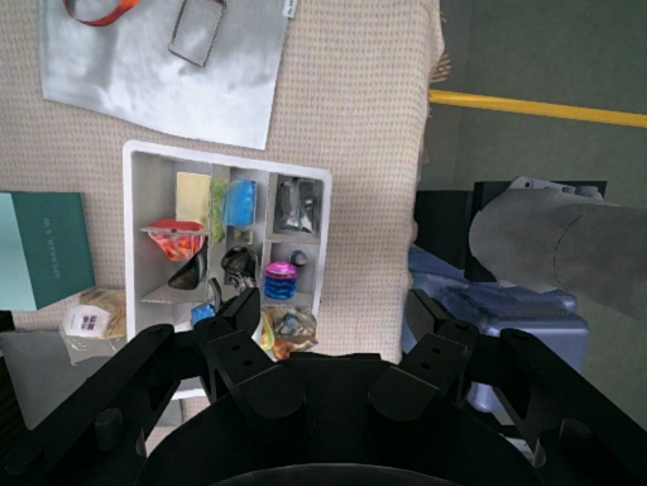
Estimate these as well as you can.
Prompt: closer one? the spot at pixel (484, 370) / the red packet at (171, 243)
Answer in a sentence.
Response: The spot at pixel (484, 370) is closest.

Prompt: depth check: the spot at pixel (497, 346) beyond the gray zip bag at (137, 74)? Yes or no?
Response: no

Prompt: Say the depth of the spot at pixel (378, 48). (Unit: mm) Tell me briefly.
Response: Estimated at 383 millimetres.

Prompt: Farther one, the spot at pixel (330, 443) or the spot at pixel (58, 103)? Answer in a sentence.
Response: The more distant is the spot at pixel (58, 103).

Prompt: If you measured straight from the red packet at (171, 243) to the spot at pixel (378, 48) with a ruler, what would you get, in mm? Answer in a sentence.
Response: I get 401 millimetres.

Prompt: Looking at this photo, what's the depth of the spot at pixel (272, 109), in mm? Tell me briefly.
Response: 397 millimetres, roughly.

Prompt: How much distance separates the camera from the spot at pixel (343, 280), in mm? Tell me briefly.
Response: 458 millimetres.

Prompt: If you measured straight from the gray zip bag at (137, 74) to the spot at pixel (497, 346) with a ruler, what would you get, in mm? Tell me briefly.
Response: Straight line: 526 millimetres.

